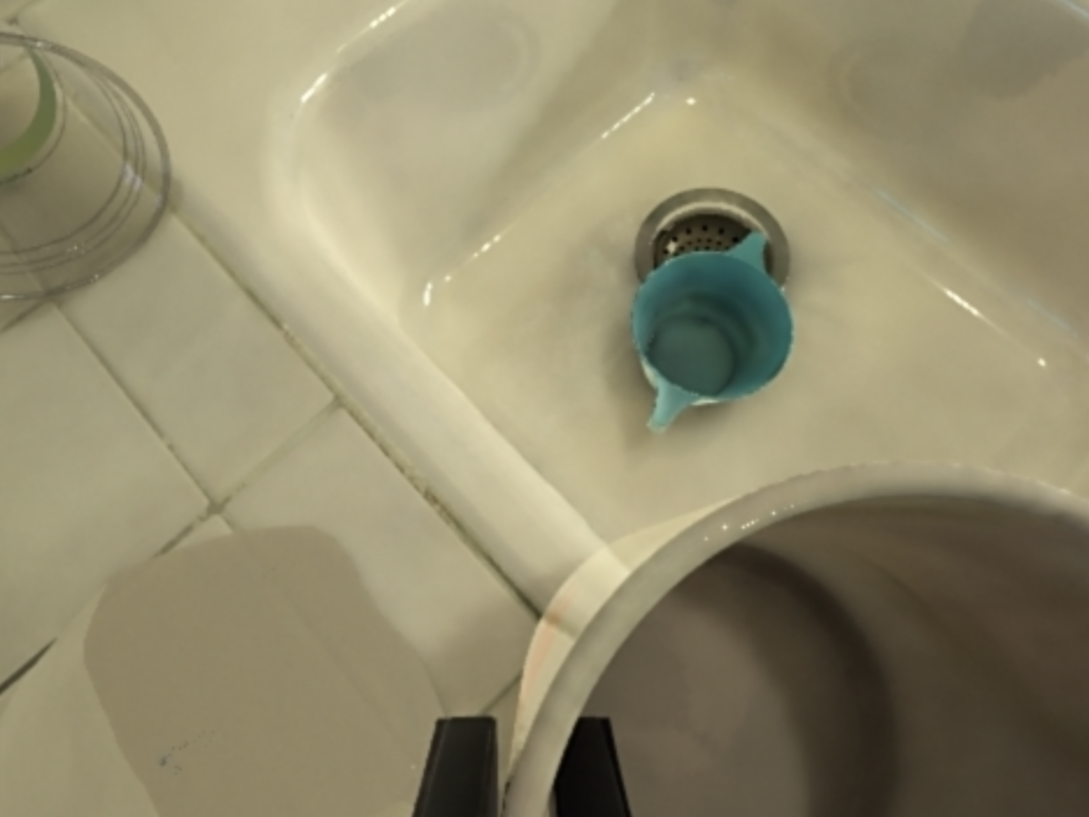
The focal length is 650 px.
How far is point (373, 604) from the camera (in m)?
0.214
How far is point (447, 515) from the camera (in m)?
0.223
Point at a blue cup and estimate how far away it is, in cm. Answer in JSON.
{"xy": [685, 334], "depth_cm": 45.9}
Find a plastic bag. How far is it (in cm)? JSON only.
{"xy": [289, 701], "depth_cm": 20.4}
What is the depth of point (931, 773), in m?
0.123
